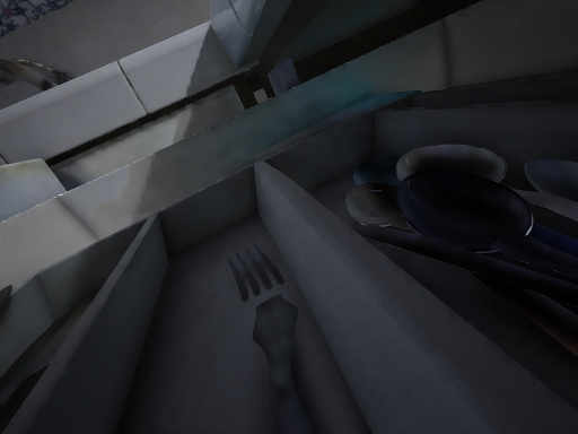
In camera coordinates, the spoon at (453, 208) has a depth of nine centimetres.
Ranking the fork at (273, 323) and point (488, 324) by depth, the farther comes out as the fork at (273, 323).
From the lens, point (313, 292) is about eight centimetres away.
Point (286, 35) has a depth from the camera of twenty-one centimetres.
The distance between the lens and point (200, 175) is twenty-eight centimetres.
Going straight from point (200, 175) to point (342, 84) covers eighteen centimetres.
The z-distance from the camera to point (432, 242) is seven centimetres.
